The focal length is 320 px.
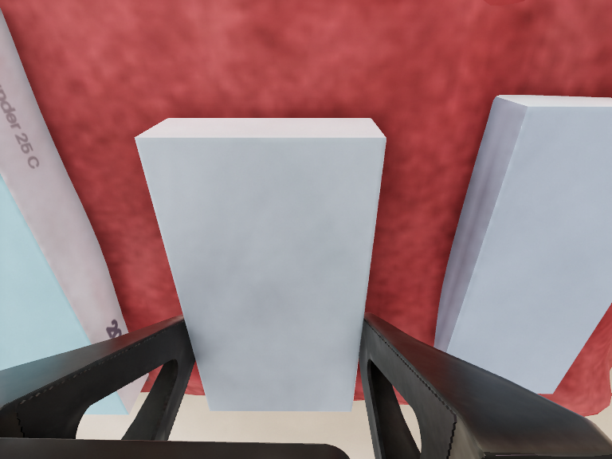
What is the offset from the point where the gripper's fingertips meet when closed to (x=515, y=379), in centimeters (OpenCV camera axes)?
(9.3, 2.3, 0.8)

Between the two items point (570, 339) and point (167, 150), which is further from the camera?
point (570, 339)

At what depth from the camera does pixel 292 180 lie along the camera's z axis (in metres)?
0.077

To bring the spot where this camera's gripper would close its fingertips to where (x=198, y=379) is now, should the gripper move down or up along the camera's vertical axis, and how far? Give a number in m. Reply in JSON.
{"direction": "down", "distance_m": 0.031}

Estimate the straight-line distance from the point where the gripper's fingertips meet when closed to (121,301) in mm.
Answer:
67

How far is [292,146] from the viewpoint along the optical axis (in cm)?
7.2

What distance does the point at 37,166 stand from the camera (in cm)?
9.4

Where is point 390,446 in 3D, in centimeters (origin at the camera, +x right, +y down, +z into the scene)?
(2.3, 5.8, 8.6)

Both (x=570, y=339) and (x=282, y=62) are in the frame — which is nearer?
(x=282, y=62)

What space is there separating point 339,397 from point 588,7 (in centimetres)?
13.5

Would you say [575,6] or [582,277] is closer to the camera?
[575,6]

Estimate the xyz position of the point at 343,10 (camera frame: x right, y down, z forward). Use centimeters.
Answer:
(1.0, -5.5, 8.1)

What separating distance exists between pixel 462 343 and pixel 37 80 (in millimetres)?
159

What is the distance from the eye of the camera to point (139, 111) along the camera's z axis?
0.319 feet

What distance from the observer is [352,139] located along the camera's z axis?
72 millimetres

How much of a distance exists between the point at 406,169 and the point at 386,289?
0.156ft

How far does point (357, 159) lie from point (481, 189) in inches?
1.78

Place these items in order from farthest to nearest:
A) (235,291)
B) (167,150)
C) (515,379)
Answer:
1. (515,379)
2. (235,291)
3. (167,150)

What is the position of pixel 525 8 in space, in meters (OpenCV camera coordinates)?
(0.054, -0.054, 0.078)

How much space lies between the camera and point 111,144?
0.335 ft

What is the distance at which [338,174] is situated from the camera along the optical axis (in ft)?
0.249

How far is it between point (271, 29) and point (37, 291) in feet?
0.353

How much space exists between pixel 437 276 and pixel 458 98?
0.063 metres

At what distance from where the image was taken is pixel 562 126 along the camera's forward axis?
0.253 feet

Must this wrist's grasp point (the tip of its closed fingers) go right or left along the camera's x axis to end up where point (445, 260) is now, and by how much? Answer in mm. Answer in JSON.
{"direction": "right", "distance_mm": 61}

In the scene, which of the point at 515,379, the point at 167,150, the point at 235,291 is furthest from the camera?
the point at 515,379

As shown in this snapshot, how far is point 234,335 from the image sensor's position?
10.5 centimetres
